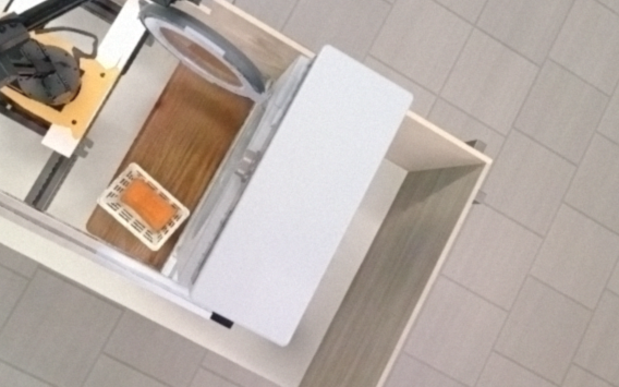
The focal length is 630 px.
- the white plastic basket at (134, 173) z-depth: 1.22 m.
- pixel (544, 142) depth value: 2.40 m.
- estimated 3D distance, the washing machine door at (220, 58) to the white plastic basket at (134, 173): 0.36 m.
